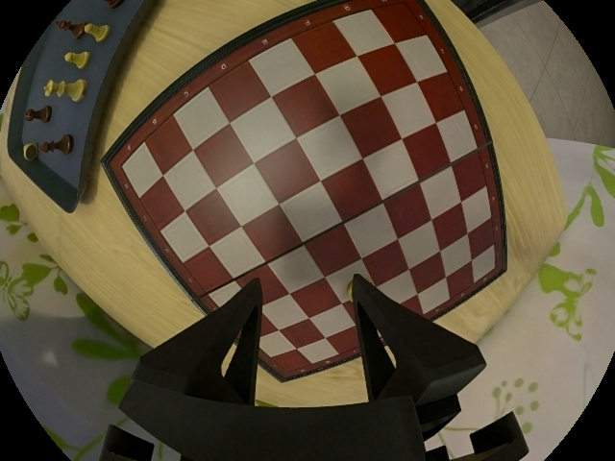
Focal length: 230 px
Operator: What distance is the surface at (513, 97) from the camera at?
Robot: 15.0 centimetres
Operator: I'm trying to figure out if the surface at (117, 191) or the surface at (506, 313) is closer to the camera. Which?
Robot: the surface at (117, 191)
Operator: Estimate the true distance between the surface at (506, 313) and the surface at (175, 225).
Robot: 47.8 centimetres
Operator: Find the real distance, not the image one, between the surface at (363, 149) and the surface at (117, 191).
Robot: 21.5 centimetres
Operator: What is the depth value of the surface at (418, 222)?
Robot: 17.4 centimetres
